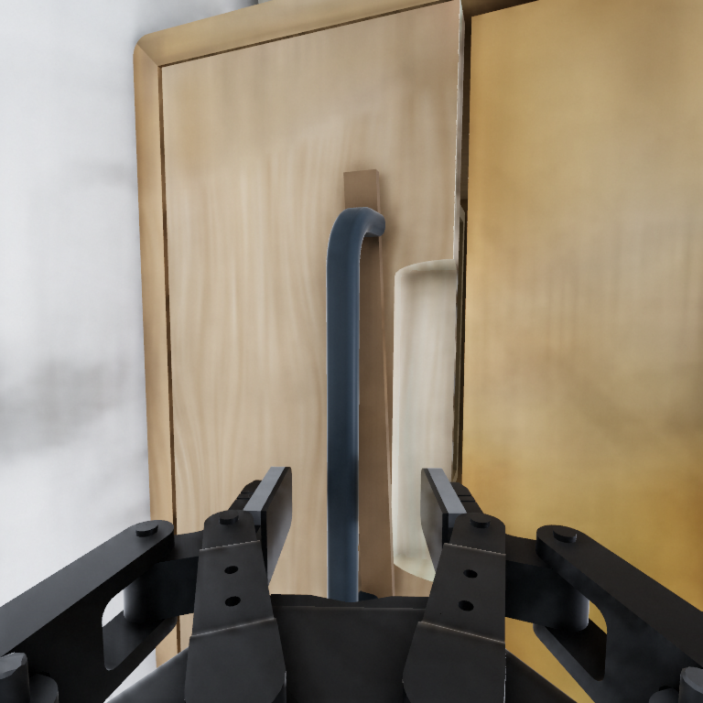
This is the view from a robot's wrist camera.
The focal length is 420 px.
What distance is the surface at (344, 638) from the camera at? [inches]
Answer: 2.7 inches
between the surface at (124, 118) and the surface at (4, 267) which is further from camera
Answer: the surface at (124, 118)
Does the gap between the lens and the surface at (253, 87) exceed 18 inches? (Y/N)
Answer: N
The surface at (685, 543) — depth? [inches]
Answer: 5.5 inches
So how far away from us is the surface at (132, 434) in this picture? [inches]
Answer: 8.2 inches
The surface at (677, 379) — depth? [inches]
Answer: 5.4 inches
